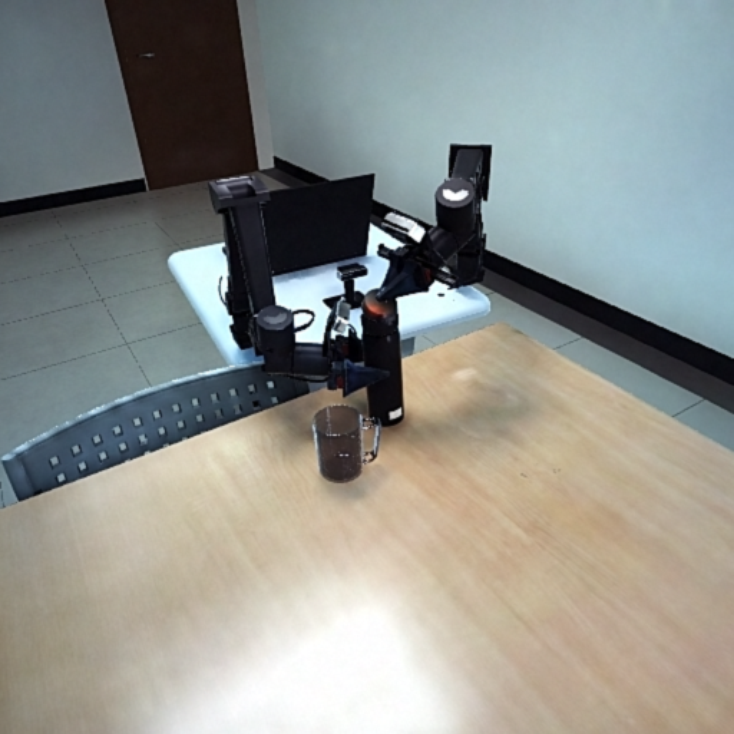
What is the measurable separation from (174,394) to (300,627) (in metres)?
0.52

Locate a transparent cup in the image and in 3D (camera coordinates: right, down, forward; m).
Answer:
[344, 463], at (-0.034, 0.148, 0.916)

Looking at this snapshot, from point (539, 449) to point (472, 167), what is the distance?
0.53 meters

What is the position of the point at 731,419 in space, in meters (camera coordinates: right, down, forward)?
(1.353, 0.194, 2.215)

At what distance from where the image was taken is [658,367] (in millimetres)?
2524

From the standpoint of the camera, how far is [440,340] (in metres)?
2.79

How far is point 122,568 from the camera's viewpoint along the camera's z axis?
817 millimetres

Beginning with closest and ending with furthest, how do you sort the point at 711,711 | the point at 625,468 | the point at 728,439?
the point at 711,711
the point at 625,468
the point at 728,439

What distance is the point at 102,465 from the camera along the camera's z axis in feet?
3.43

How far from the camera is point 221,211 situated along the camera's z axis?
102.9 cm

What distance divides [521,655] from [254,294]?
678mm

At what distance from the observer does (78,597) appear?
780 millimetres

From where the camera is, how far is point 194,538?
857 mm

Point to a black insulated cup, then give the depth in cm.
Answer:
(374, 329), 95.4 cm

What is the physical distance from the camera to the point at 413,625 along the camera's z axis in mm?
727

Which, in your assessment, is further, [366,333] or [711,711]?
[366,333]

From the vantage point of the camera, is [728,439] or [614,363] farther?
[614,363]

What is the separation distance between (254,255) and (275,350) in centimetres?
17.1

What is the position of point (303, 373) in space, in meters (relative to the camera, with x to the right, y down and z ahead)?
(-0.108, 0.011, 1.011)
